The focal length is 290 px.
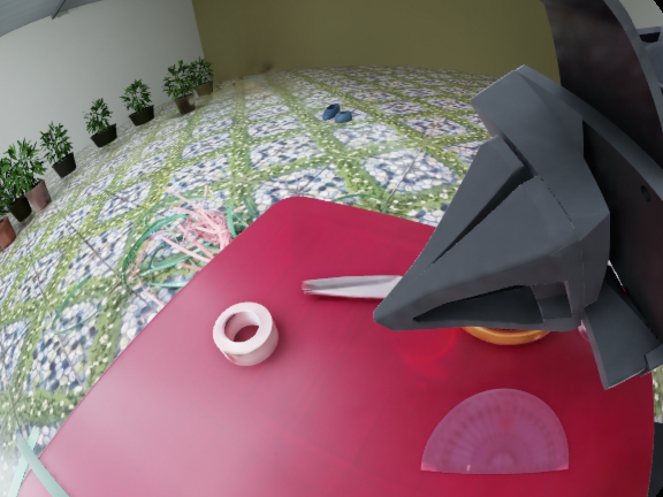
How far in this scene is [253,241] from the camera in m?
0.285

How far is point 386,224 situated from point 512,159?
0.727 ft

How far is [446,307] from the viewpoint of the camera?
10.2 centimetres

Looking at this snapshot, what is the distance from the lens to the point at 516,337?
0.532 ft

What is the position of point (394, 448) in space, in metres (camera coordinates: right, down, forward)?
(0.037, 0.114, 0.134)

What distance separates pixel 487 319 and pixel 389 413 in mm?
97

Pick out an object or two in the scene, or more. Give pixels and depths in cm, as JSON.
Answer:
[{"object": "orange handled scissors", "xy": [379, 288], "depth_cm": 21.4}, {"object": "clear protractor", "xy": [509, 441], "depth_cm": 12.0}, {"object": "tape roll", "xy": [257, 352], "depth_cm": 17.5}]

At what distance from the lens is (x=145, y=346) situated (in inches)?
7.73

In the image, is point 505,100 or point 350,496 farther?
point 350,496

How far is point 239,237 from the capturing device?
0.959 feet

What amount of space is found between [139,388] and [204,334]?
0.236 ft

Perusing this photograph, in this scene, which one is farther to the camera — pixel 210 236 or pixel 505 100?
pixel 210 236

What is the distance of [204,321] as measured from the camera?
21.4cm

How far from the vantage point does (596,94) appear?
41mm

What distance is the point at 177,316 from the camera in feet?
0.719

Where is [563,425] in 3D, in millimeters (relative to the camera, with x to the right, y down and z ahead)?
(152, 114, 117)

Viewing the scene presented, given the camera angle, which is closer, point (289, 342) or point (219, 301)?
point (289, 342)

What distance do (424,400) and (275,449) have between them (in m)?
0.095
